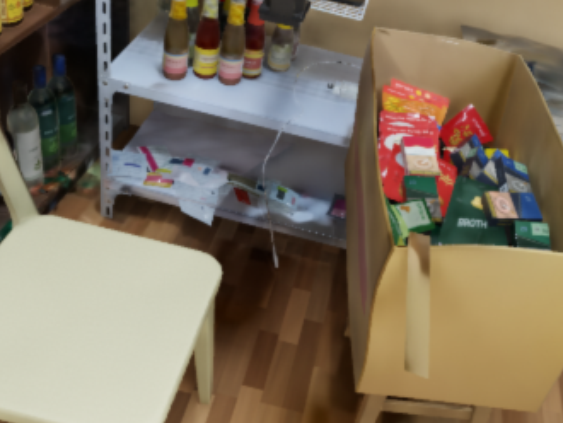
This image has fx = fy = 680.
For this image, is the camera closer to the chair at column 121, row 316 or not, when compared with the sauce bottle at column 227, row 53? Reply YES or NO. YES
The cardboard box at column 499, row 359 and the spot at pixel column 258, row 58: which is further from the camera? The spot at pixel column 258, row 58, by depth.
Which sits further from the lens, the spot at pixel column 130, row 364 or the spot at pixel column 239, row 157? The spot at pixel column 239, row 157, I'd say.
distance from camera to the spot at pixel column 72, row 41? Close to 1992 millimetres.
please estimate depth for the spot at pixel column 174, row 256 Close to 1242 millimetres.
